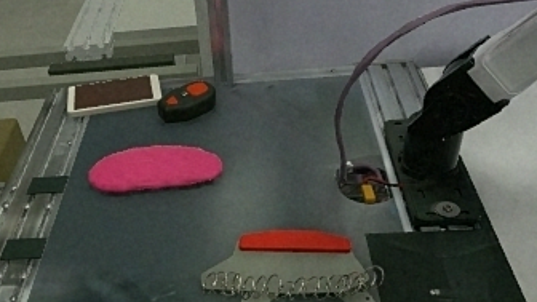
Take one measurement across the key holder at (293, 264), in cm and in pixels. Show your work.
True size ~ 17.2 cm
Opposite edges: (214, 265), (378, 265)
Size in the image = 378 - 214 = 164 px
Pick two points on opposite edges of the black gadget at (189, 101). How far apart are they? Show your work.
True size ~ 9.1 cm
Opposite edges: (158, 114), (215, 91)
Size in the image = sqrt((215 - 158)**2 + (114 - 91)**2) = 61 px
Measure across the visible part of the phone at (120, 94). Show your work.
True size ~ 14.8 cm
Opposite edges: (67, 102), (159, 89)
Size in the image = sqrt((159 - 67)**2 + (102 - 89)**2) = 93 px
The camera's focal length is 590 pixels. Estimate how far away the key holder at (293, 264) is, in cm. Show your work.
Distance from the camera = focal length * true size / size in the image = 590 * 17.2 / 164 = 61.9 cm
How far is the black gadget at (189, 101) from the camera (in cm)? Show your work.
Distance from the camera = focal length * true size / size in the image = 590 * 9.1 / 61 = 88.0 cm
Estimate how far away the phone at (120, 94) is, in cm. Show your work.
Distance from the camera = focal length * true size / size in the image = 590 * 14.8 / 93 = 93.9 cm
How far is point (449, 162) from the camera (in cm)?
67.4
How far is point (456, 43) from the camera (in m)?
0.91
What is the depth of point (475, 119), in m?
0.60
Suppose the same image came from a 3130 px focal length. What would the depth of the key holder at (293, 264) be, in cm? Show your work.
Distance from the camera = focal length * true size / size in the image = 3130 * 17.2 / 164 = 328.3 cm
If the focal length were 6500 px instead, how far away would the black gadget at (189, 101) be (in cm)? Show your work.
Distance from the camera = focal length * true size / size in the image = 6500 * 9.1 / 61 = 969.7 cm
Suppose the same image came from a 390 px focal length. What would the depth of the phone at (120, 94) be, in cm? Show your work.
Distance from the camera = focal length * true size / size in the image = 390 * 14.8 / 93 = 62.1 cm
